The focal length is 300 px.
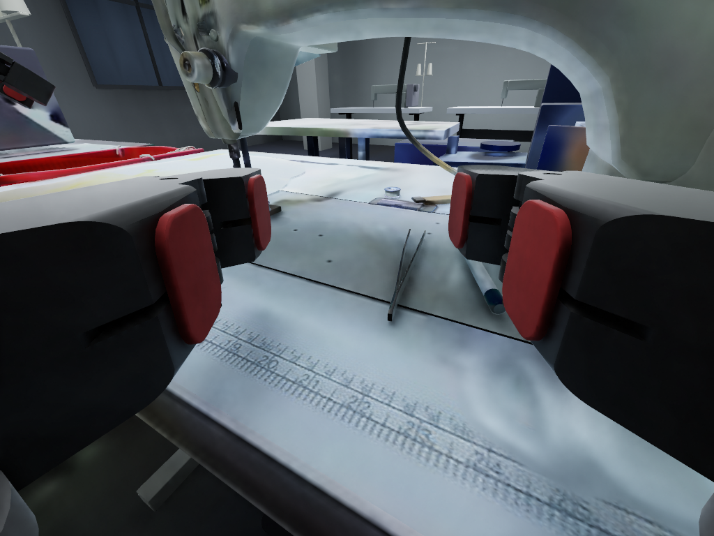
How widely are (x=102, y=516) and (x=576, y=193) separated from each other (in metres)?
1.111

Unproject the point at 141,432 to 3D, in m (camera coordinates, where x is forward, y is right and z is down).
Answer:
(0.895, -0.650, 0.495)

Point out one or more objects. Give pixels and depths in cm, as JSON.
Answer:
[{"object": "dark tweezers", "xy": [412, 264], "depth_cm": 21.6}, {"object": "thread tension knob", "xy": [199, 63], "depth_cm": 21.4}, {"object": "red basket", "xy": [68, 165], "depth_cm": 74.2}]

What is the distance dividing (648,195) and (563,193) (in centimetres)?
1.5

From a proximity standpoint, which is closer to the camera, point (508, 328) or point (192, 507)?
point (508, 328)

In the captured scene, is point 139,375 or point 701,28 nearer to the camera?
point 139,375

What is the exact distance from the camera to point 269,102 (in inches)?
11.20

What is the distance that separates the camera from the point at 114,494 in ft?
2.474

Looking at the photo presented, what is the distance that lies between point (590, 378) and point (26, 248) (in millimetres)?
103

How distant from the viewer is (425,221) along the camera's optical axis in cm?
30.8

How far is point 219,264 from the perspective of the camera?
0.118m

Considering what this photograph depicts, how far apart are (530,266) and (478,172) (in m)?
0.067

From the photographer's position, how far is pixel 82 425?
0.055 m

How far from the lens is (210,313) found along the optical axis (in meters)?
0.084

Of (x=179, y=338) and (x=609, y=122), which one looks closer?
(x=179, y=338)

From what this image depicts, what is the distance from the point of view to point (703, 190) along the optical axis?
0.068 m

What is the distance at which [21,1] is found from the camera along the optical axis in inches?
31.72

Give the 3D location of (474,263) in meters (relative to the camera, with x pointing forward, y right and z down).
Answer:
(0.211, 0.084, -0.003)
